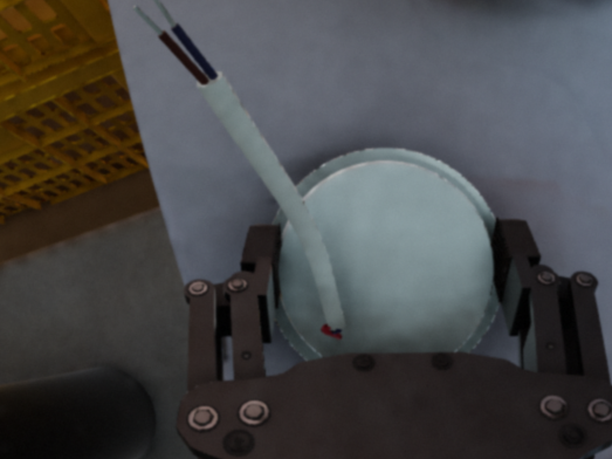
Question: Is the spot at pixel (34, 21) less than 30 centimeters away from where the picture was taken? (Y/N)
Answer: N

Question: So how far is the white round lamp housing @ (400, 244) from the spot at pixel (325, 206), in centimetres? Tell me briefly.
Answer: Around 2.3 centimeters.

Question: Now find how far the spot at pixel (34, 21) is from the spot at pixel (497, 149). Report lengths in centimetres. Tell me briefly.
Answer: Roughly 49.7 centimeters.

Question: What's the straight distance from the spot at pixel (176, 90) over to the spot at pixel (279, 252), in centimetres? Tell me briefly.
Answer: About 8.4 centimeters apart.

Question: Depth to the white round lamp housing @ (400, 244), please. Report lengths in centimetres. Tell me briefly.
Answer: That's 16.8 centimeters.

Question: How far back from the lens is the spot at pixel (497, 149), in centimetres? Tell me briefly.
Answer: It's about 20.9 centimeters away.

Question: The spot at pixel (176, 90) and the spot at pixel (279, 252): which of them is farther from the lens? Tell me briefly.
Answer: The spot at pixel (176, 90) is further.

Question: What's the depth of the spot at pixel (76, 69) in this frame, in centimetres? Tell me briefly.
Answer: Roughly 63.6 centimeters from the viewpoint.

